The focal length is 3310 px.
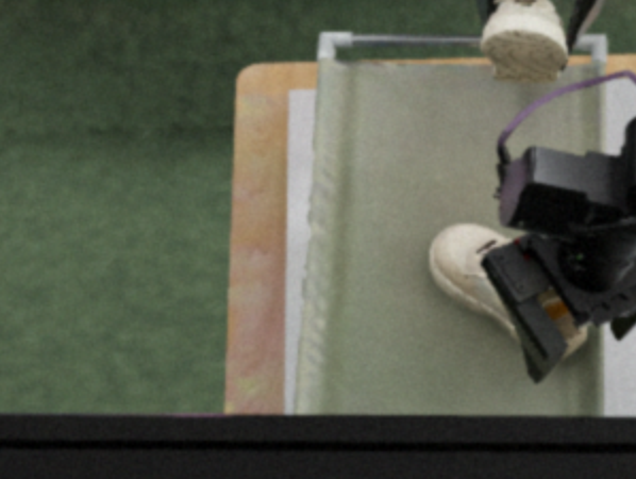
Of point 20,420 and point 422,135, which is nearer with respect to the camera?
point 20,420

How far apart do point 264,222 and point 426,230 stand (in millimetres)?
312

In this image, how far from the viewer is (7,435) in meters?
1.347

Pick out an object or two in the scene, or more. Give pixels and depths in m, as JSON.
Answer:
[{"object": "sneaker", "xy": [522, 56], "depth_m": 2.904}]

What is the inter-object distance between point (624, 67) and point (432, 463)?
2.018 m

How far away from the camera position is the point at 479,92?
9.987 ft

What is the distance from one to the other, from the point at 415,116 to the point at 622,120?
304 mm

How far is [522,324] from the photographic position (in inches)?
107.40

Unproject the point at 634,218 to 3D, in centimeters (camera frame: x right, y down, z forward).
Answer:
(24.5, -1.6, 256.1)

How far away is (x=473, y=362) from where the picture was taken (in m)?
2.872

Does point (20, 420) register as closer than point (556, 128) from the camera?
Yes

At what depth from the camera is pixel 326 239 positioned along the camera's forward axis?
295.2 cm

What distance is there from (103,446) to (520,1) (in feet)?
5.300

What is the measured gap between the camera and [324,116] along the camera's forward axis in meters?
3.029

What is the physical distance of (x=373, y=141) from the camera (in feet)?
9.897

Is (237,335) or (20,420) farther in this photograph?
(237,335)

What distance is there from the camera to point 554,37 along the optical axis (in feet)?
9.384

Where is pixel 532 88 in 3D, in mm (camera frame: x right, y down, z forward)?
(197, -139, 3043)
